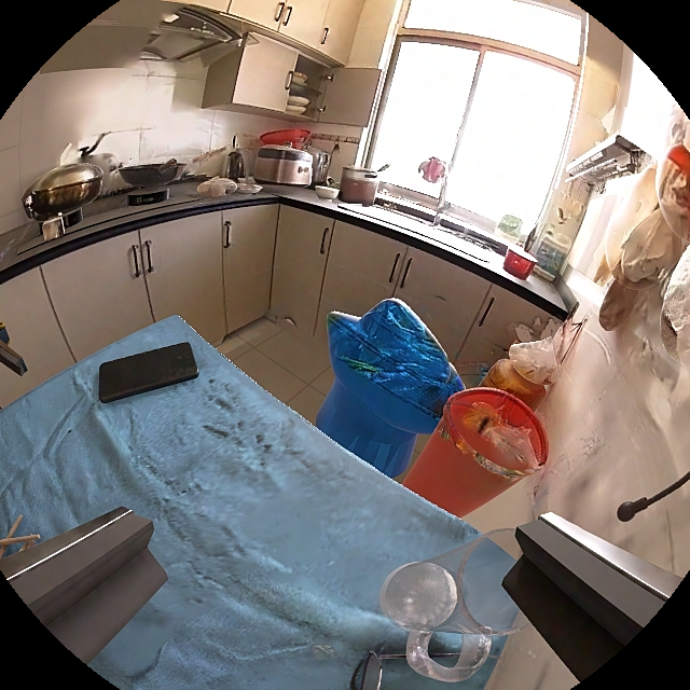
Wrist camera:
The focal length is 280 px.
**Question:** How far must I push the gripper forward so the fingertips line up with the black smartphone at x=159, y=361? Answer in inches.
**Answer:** 11.8 in

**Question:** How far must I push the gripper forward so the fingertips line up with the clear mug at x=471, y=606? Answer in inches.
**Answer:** 4.8 in

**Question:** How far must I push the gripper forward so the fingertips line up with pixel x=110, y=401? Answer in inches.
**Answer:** 9.2 in

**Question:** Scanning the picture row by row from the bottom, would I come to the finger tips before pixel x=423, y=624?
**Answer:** no

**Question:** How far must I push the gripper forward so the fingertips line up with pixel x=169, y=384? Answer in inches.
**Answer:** 11.2 in

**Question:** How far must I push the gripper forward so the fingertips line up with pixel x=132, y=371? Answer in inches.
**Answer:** 10.7 in

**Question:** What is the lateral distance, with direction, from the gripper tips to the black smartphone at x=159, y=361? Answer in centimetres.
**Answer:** left: 28.1 cm

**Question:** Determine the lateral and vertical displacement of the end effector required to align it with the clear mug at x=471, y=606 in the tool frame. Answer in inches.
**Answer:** right: 4.9 in, down: 7.1 in

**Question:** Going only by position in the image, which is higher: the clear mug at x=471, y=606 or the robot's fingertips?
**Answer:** the robot's fingertips

